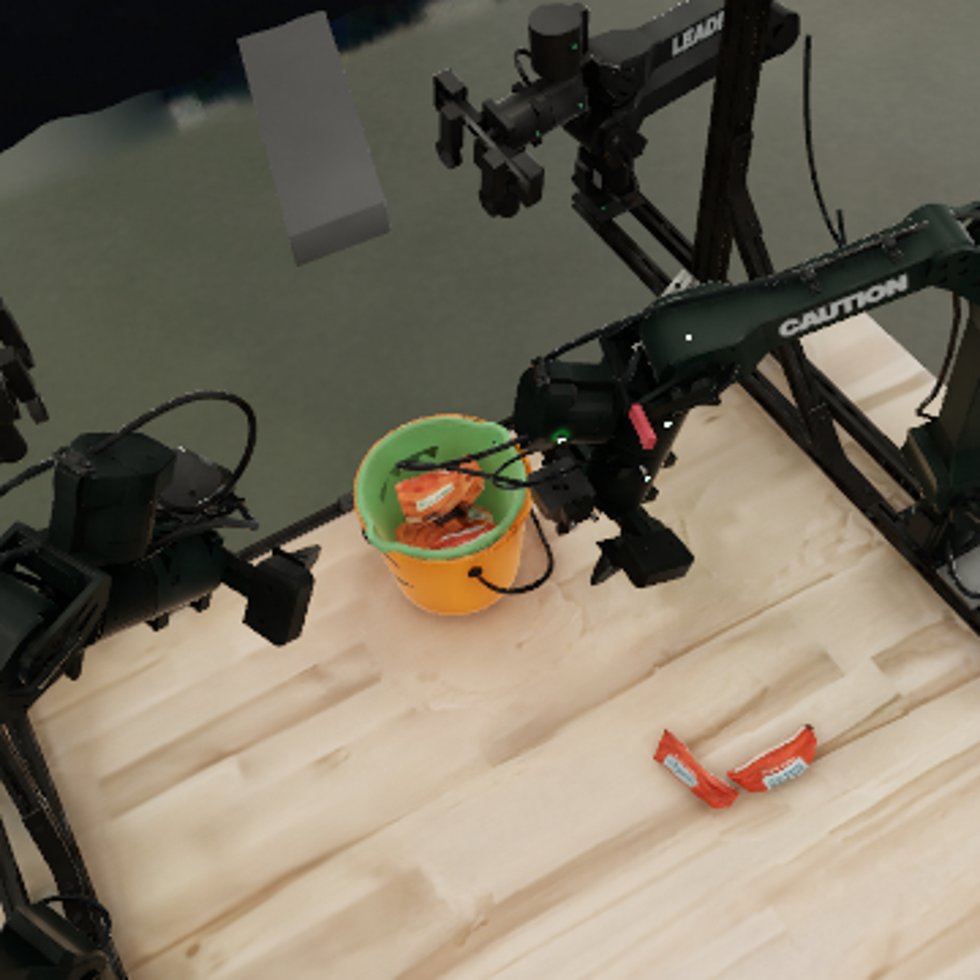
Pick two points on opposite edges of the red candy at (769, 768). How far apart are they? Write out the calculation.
Real size ≈ 8.4 cm
Edge pixels: (741, 786), (816, 740)
Size in pixels = √((816 - 741)² + (786 - 740)²) = 88 px
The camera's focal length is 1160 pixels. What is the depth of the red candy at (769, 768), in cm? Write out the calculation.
Distance from the camera = focal length · real size / size in pixels = 1160 · 8.4 / 88 = 110.7 cm
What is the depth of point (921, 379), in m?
1.30
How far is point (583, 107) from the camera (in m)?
1.31
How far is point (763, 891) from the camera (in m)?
1.01
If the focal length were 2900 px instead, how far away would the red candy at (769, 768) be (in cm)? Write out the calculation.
Distance from the camera = focal length · real size / size in pixels = 2900 · 8.4 / 88 = 276.8 cm
